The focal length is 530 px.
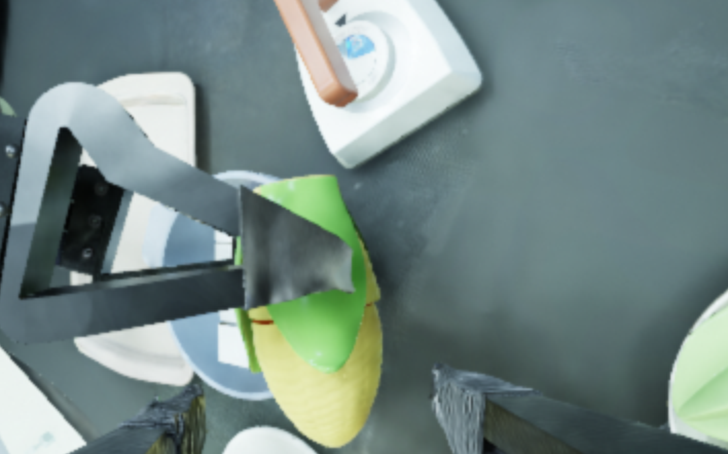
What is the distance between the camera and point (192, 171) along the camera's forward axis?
111 mm

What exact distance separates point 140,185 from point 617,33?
0.207 m

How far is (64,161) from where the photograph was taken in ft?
0.337

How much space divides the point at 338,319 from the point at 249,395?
0.149 metres

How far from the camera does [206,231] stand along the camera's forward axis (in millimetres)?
308

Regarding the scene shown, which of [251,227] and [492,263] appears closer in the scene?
[251,227]

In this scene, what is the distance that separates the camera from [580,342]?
9.75 inches

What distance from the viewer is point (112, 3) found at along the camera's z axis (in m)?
0.385

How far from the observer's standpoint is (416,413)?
28.1 centimetres

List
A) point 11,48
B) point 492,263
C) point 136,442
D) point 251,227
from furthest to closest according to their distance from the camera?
1. point 11,48
2. point 492,263
3. point 251,227
4. point 136,442

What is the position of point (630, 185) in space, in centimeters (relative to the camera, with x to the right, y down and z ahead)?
(9.8, -1.5, 24.0)

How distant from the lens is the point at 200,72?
0.344 metres

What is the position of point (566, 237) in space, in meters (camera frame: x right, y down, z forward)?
(0.079, 0.006, 0.250)

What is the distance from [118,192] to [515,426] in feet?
0.459

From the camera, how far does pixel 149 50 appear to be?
367 mm

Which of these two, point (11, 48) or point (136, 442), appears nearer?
point (136, 442)
